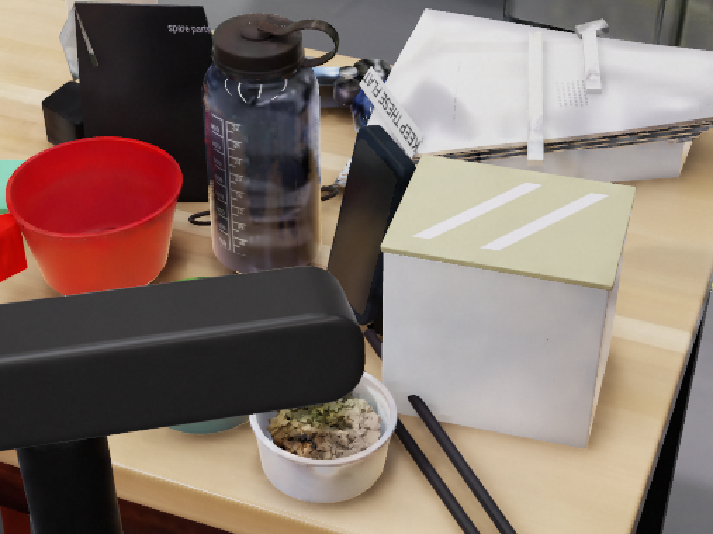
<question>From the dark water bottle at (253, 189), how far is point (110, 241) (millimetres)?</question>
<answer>Measured point to point, the dark water bottle at (253, 189) and point (110, 241) are 117 millimeters apart.</answer>
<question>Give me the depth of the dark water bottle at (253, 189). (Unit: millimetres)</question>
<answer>Along the camera's viewing axis, the dark water bottle at (253, 189) is 1088 millimeters out.</answer>
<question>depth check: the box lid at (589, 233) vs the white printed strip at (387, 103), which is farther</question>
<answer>From the camera's viewpoint, the farther of the box lid at (589, 233) and the white printed strip at (387, 103) is the white printed strip.</answer>
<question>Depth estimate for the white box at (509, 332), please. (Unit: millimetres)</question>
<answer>The white box at (509, 332) appears at a camera distance of 951 millimeters.</answer>
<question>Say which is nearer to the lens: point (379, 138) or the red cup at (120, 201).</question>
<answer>Out of point (379, 138) and the red cup at (120, 201), closest to the camera is point (379, 138).</answer>
